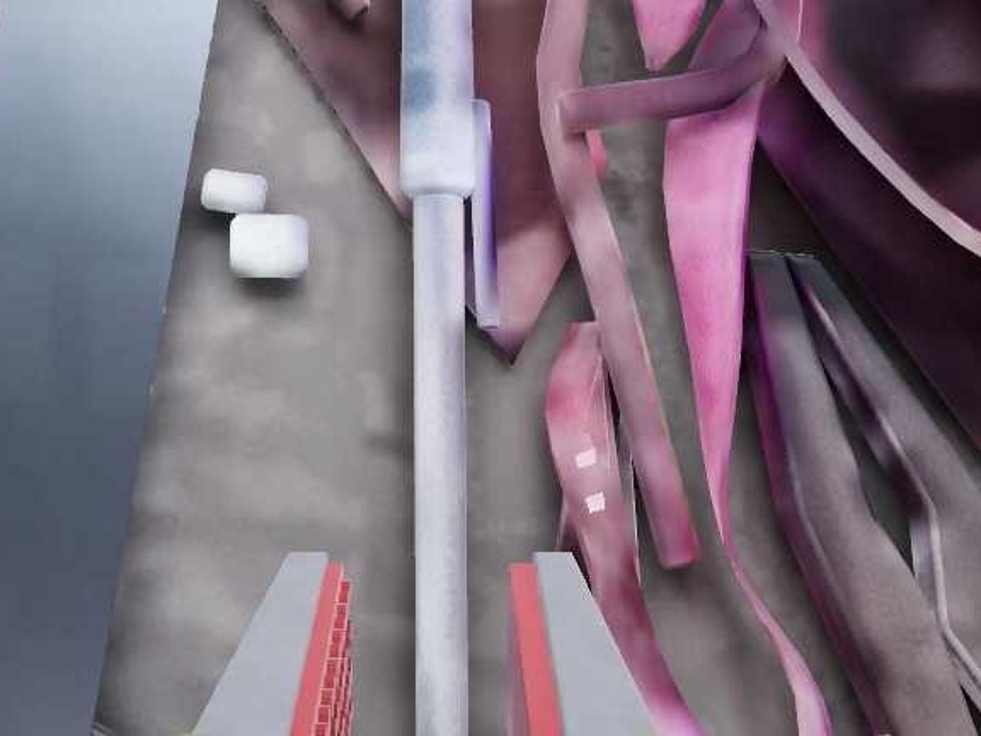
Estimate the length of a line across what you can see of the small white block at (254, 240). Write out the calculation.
Physical span ≈ 1.4 cm
Edges: (254, 175), (254, 277)
Span in the image = 277 − 175 = 102 px
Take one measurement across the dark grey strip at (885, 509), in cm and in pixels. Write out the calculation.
Physical span ≈ 2.8 cm
Edges: (793, 553), (968, 470)
Span in the image = √((968 − 793)² + (553 − 470)²) = 194 px
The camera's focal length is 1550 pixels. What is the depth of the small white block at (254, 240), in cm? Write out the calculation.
Distance = focal length × physical span / span in the image = 1550 × 1.4 / 102 = 21.3 cm
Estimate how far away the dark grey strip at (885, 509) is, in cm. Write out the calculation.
Distance = focal length × physical span / span in the image = 1550 × 2.8 / 194 = 22.4 cm
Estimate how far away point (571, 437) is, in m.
0.219
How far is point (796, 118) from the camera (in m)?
0.223
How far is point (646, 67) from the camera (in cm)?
22.3
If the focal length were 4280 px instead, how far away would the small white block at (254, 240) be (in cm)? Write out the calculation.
Distance = focal length × physical span / span in the image = 4280 × 1.4 / 102 = 58.7 cm
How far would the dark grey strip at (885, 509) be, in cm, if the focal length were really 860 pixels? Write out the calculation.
Distance = focal length × physical span / span in the image = 860 × 2.8 / 194 = 12.4 cm
